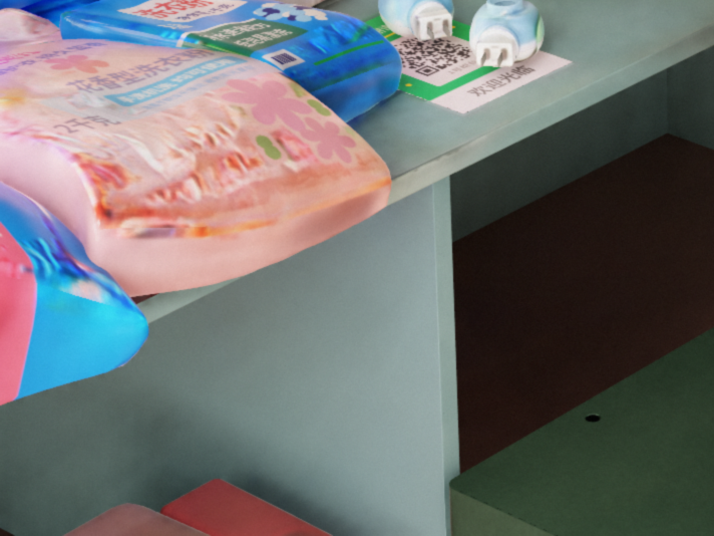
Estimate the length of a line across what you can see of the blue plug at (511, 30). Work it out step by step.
True span ≈ 5.6 cm
Opposite edges: (470, 30), (544, 30)
Span in pixels = 544 - 470 = 74 px
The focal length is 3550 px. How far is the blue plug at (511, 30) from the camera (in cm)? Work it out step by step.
Distance from the camera = focal length × true span / span in pixels = 3550 × 5.6 / 74 = 268.6 cm
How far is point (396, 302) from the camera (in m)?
2.604
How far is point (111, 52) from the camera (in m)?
2.467
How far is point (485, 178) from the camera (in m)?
3.562
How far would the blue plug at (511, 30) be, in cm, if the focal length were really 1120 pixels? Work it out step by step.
Distance from the camera = focal length × true span / span in pixels = 1120 × 5.6 / 74 = 84.8 cm
